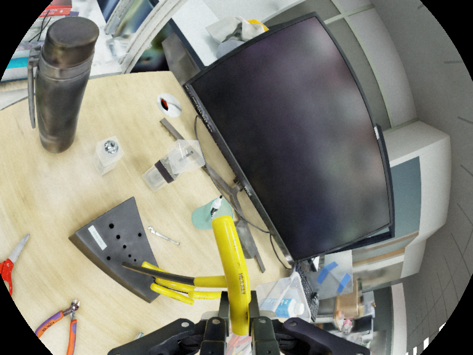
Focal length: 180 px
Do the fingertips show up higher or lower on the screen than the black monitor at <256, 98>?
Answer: Lower
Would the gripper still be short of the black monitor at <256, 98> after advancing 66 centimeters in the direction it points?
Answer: Nope
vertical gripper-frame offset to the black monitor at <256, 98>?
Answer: Up by 33.0 centimeters
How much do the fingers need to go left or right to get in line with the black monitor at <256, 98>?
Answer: Right by 4.9 centimeters
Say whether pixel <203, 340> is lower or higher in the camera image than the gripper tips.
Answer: Lower
